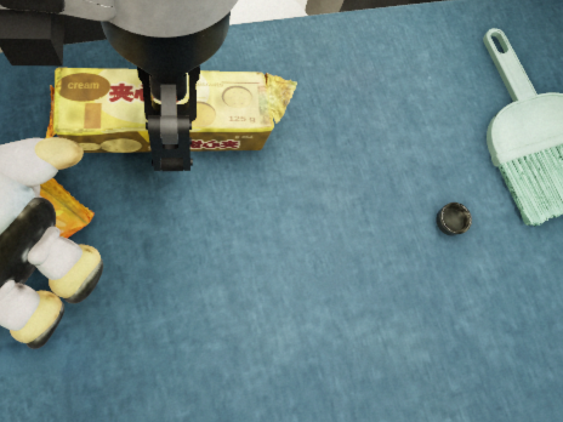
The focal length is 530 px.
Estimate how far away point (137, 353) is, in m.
0.393
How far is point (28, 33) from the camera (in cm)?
25.2
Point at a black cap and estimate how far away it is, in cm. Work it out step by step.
Location: (458, 216)
Opposite edges: (438, 227), (469, 211)
Apparent size = sqrt((469 - 438)^2 + (227 - 211)^2) = 35 px
Actual size ≈ 2.9 cm
Distance from the camera = focal length * actual size / apparent size = 530 * 2.9 / 35 = 43.9 cm
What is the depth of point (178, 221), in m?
0.426
